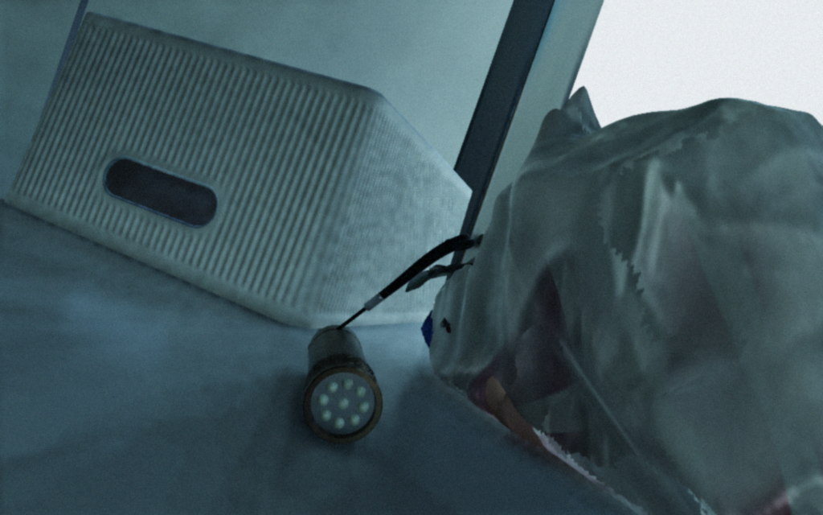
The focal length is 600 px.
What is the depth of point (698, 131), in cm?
18.7
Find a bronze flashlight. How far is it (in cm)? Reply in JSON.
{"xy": [328, 385], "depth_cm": 20.6}
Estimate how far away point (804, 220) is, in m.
0.180
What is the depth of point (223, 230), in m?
0.403
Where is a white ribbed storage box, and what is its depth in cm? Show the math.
Position in the image: (219, 169)
Edge pixels: (201, 288), (296, 67)
Size in the image = √((296 - 201)² + (288 - 67)²) = 241 px
Physical size ≈ 16.3 cm
Depth = focal length × physical size / size in the image = 600 × 16.3 / 241 = 40.6 cm
